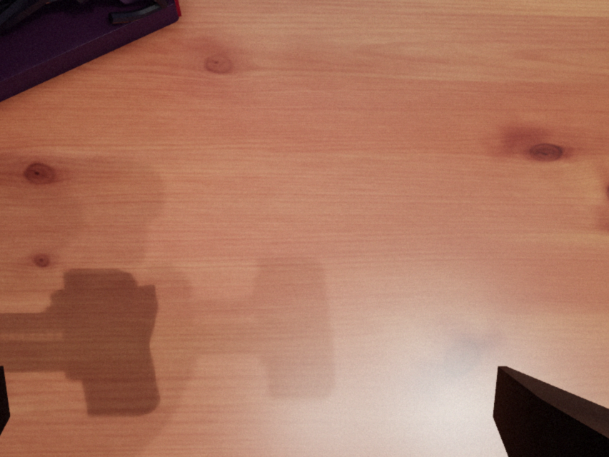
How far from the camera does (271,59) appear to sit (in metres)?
0.31

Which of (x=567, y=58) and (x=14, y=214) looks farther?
(x=567, y=58)

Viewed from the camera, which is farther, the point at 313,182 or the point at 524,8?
the point at 524,8

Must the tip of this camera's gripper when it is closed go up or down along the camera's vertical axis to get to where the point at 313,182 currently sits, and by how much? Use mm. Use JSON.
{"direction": "up", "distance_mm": 58}

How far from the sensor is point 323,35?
1.052 ft

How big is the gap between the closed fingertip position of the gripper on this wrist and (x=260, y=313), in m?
0.19

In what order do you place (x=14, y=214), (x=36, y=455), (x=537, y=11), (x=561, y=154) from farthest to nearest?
(x=537, y=11), (x=561, y=154), (x=14, y=214), (x=36, y=455)

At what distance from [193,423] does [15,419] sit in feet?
0.29

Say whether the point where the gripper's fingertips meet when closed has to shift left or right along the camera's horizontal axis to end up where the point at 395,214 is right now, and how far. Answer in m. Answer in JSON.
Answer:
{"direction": "right", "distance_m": 0.062}

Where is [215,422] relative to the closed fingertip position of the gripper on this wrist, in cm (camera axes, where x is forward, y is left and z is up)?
(17.4, 3.7, -7.0)

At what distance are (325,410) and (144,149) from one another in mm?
177

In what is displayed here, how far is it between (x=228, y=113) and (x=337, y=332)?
0.14 metres

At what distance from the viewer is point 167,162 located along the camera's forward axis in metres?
0.29

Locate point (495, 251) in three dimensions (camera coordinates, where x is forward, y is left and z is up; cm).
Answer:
(30.1, -11.0, -1.3)

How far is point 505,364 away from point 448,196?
99 mm

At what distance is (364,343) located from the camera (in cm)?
28.2

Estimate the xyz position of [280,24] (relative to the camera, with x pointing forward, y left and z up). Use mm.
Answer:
(319, 15, 127)

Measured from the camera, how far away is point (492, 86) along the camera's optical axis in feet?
1.06

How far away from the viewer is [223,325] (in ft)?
0.91

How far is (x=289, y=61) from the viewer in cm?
31.4

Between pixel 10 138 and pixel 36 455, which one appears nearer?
pixel 36 455

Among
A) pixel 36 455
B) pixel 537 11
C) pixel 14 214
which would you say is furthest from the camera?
pixel 537 11

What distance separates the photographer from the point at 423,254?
11.67 inches

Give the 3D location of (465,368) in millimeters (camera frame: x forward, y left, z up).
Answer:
(285, -88, -77)

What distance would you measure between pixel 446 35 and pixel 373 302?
176 mm

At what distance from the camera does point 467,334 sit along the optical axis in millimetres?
289

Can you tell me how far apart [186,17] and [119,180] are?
110mm
